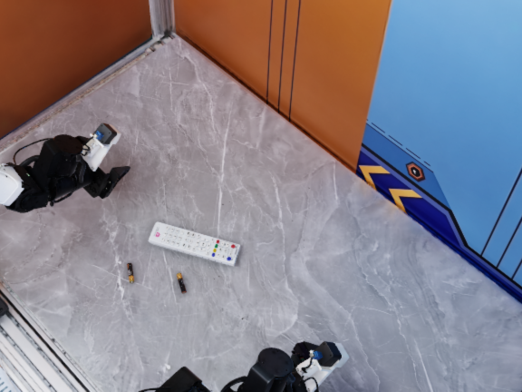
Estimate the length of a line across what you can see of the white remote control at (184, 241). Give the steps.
Actual size ~ 18.3 cm
Edges: (151, 232), (237, 256)
Size in pixels = sqrt((237 - 151)**2 + (256 - 232)**2) = 89 px
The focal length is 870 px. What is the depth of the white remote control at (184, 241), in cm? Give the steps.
Depth = focal length * actual size / size in pixels = 870 * 18.3 / 89 = 178.9 cm
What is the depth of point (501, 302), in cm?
169.0
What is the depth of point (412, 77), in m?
1.577
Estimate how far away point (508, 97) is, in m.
1.421
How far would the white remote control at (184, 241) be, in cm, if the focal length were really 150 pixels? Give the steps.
Depth = focal length * actual size / size in pixels = 150 * 18.3 / 89 = 30.8 cm
